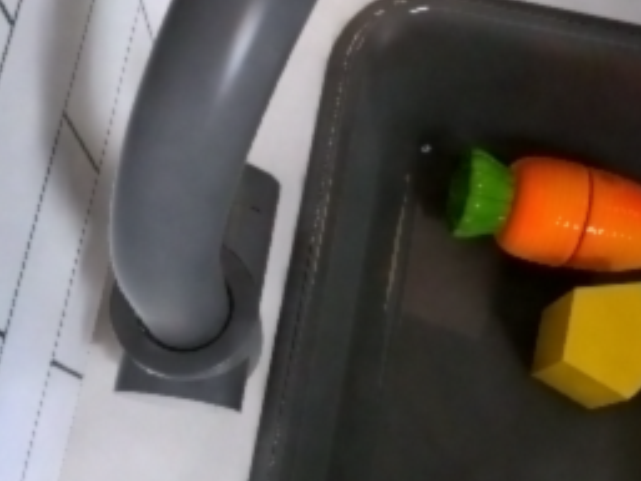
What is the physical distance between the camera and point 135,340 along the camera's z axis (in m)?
0.209

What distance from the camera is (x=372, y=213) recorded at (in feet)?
1.055

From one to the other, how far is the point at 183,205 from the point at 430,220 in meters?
0.197

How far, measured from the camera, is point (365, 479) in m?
0.307

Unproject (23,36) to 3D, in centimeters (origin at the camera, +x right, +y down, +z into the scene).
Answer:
(-5.3, -3.6, 16.9)

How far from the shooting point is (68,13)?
191 mm

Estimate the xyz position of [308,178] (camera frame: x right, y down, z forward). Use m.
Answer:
(-0.003, -0.018, 0.269)

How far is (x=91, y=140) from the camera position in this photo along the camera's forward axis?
0.223 meters

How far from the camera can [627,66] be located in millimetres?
289

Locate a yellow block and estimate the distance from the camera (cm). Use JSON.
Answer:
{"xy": [632, 335], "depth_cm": 28.3}

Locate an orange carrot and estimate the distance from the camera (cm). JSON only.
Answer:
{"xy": [554, 193], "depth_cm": 29.7}

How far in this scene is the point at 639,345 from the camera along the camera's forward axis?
0.927ft

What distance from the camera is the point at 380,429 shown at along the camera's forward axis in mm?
312
